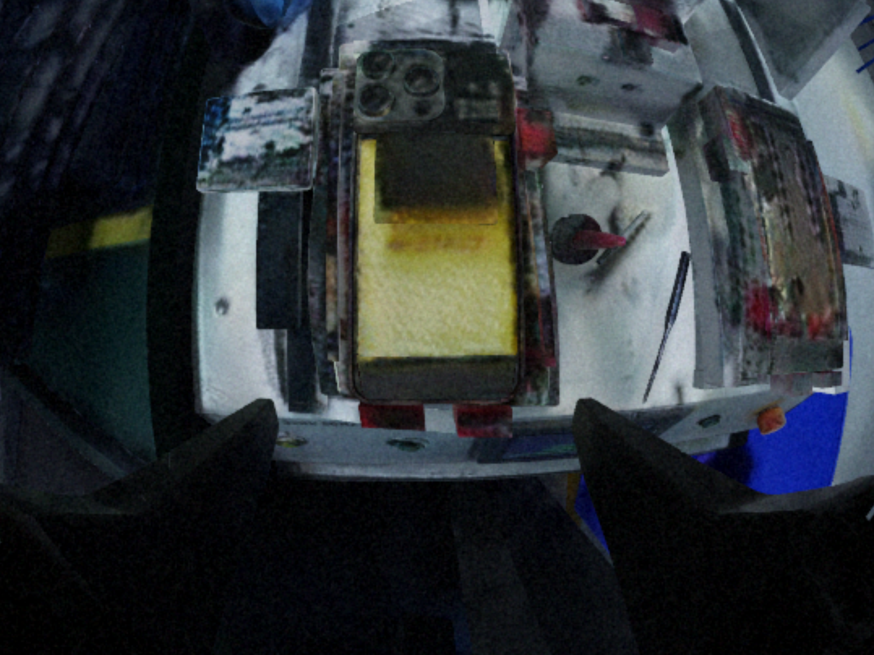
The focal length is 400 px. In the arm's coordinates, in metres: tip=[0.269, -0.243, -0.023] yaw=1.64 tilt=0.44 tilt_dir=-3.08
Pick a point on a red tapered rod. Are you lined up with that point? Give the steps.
Red tapered rod: at (582, 239)
Spot straight below the gripper: (424, 394)
Offset right in the image ≈ 0.091 m
Offset up in the image ≈ 0.078 m
Image right, in the arm's axes = (cos(yaw), sin(yaw)) = (cos(1.64), sin(1.64)) = (-0.069, 0.998)
Image up, in the arm's axes = (-sin(yaw), cos(yaw)) = (-0.998, -0.069)
Move = offset right * image right + offset up * image up = 0.091 * (-0.069, 0.998) + 0.078 * (-0.998, -0.069) = (-0.084, 0.085) m
New position = tip + move = (0.269, -0.243) + (-0.084, 0.085) = (0.185, -0.158) m
Distance to move = sqrt((-0.084)^2 + 0.085^2) = 0.120 m
Lined up (within 0.02 m)? 0.120 >= 0.02, so no
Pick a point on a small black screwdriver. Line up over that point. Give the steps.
Small black screwdriver: at (676, 300)
Spot straight below the gripper: (424, 394)
Offset right in the image ≈ 0.174 m
Offset up in the image ≈ 0.047 m
Image right, in the arm's axes = (cos(yaw), sin(yaw)) = (cos(1.64), sin(1.64)) = (-0.069, 0.998)
Image up, in the arm's axes = (-sin(yaw), cos(yaw)) = (-0.998, -0.069)
Move = offset right * image right + offset up * image up = 0.174 * (-0.069, 0.998) + 0.047 * (-0.998, -0.069) = (-0.059, 0.170) m
New position = tip + move = (0.269, -0.243) + (-0.059, 0.170) = (0.210, -0.073) m
Distance to move = sqrt((-0.059)^2 + 0.170^2) = 0.180 m
Lined up before the move (within 0.02 m)? 0.180 >= 0.02, so no
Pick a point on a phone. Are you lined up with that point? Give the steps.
Phone: at (428, 198)
Spot straight below the gripper: (424, 394)
Offset right in the image ≈ 0.001 m
Offset up in the image ≈ 0.076 m
Image right, in the arm's axes = (cos(yaw), sin(yaw)) = (cos(1.64), sin(1.64)) = (-0.069, 0.998)
Image up, in the arm's axes = (-sin(yaw), cos(yaw)) = (-0.998, -0.069)
Move = offset right * image right + offset up * image up = 0.001 * (-0.069, 0.998) + 0.076 * (-0.998, -0.069) = (-0.076, -0.004) m
New position = tip + move = (0.269, -0.243) + (-0.076, -0.004) = (0.193, -0.247) m
Distance to move = sqrt((-0.076)^2 + (-0.004)^2) = 0.076 m
Lined up (within 0.02 m)? 0.076 >= 0.02, so no
